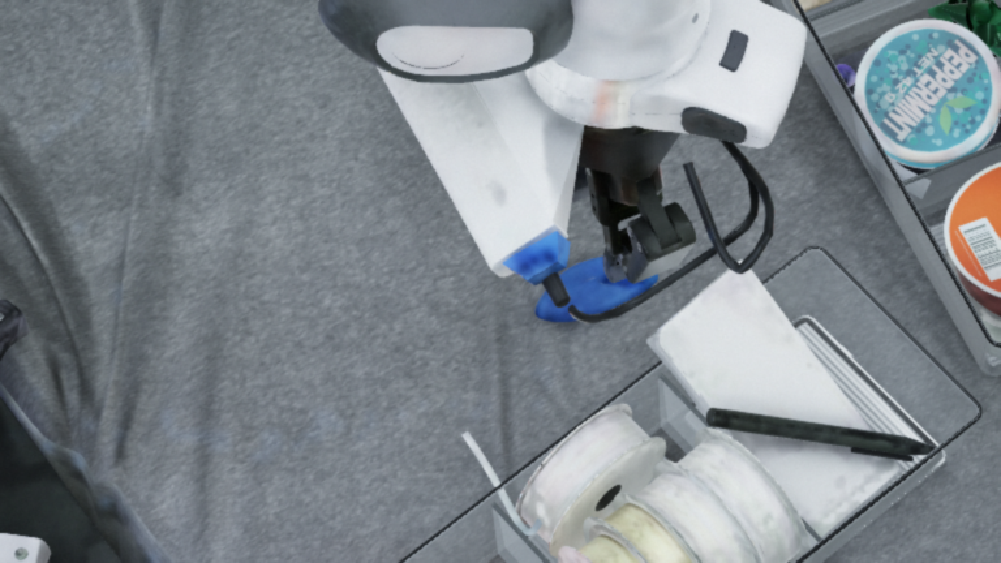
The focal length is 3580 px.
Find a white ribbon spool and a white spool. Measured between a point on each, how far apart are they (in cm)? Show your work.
White ribbon spool: at (700, 531), depth ≈ 175.0 cm
White spool: at (716, 456), depth ≈ 177.3 cm
Difference across the image ≈ 3.6 cm
Depth difference = 177.3 − 175.0 = 2.3 cm
Straight-line distance = √(difference across the image² + depth difference²) = √(3.6² + 2.3²) = 4.3 cm
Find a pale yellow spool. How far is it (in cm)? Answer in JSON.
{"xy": [664, 540], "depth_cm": 174.6}
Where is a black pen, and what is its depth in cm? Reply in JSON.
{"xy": [905, 446], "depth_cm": 183.7}
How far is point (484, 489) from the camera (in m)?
1.849
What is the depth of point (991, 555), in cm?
183.1
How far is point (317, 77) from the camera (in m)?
1.963
